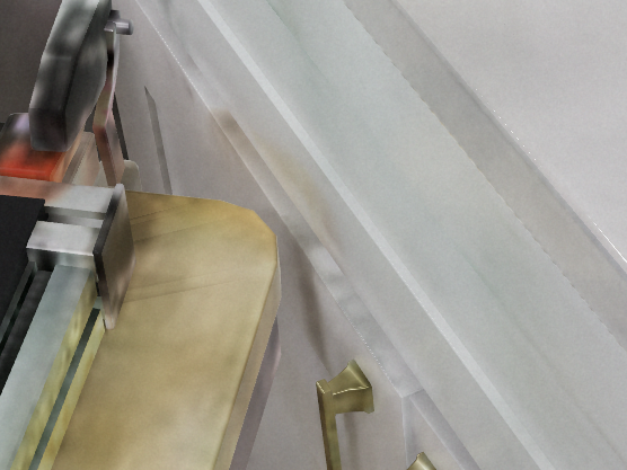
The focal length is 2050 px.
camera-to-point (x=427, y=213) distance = 80 centimetres
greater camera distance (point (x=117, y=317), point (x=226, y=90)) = point (x=226, y=90)
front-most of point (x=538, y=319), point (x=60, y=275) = point (x=538, y=319)
